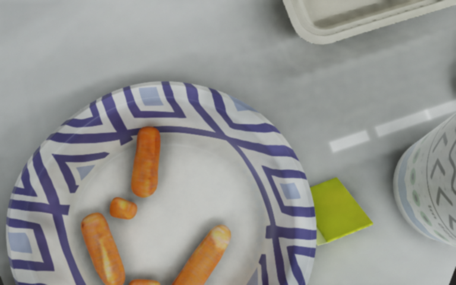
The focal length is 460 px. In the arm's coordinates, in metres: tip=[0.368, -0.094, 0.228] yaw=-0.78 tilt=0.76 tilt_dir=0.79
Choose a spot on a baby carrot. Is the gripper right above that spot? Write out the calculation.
Baby carrot: at (147, 162)
Going straight down, the gripper lands at: (228, 228)
Error right in the image ~ -0.044 m
Error up in the image ~ 0.034 m
Image right, in the arm's axes = (cos(yaw), sin(yaw)) = (cos(-0.78), sin(-0.78)) = (0.711, -0.703)
Image up, in the arm's axes = (-sin(yaw), cos(yaw)) = (0.703, 0.711)
Move = error right * image right + error up * image up = -0.044 * (0.711, -0.703) + 0.034 * (0.703, 0.711) = (-0.007, 0.055) m
Goal = tip + move = (0.368, -0.094) + (-0.007, 0.055) = (0.361, -0.039) m
Distance to move = sqrt((-0.007)**2 + 0.055**2) = 0.055 m
Lined up (within 0.02 m)? 0.055 >= 0.02, so no
